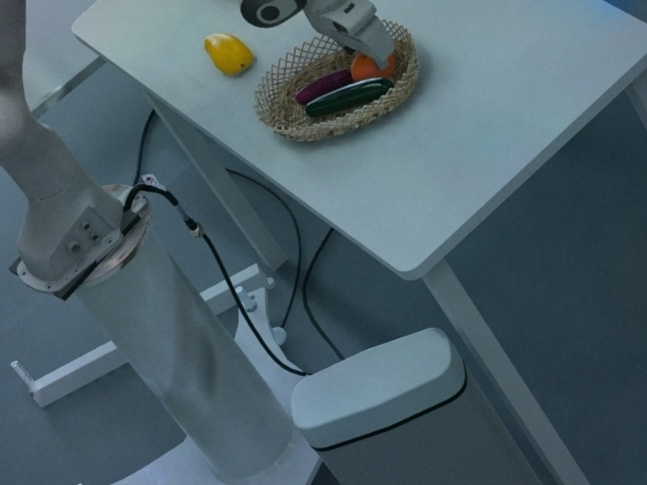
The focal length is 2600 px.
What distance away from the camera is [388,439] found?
4.382 metres

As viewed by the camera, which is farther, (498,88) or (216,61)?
(216,61)

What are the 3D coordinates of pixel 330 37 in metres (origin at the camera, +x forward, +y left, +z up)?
(4.509, -0.012, 0.356)

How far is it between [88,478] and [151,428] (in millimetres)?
166

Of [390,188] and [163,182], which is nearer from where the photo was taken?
[390,188]

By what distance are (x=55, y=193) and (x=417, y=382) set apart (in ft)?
2.376

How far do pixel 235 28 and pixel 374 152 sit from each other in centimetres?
54.1

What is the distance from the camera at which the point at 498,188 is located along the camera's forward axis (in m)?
4.229

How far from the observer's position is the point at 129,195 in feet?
15.123

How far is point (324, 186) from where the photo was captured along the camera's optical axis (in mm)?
4428

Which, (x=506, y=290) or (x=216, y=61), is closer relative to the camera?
(x=216, y=61)

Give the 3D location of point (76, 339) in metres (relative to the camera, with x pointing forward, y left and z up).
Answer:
(5.664, 0.538, -0.212)

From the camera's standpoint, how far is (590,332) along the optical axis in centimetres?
499.0

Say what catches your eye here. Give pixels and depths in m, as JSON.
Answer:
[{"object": "yellow papaya", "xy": [232, 59], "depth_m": 4.720}, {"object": "green cucumber", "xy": [339, 99], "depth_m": 4.489}, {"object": "brown wicker basket", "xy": [344, 121], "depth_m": 4.437}]

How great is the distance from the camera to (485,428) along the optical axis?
4412mm

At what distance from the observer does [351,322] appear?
5.307 meters

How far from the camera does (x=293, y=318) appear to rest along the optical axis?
539.5cm

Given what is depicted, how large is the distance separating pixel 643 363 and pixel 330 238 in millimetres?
892
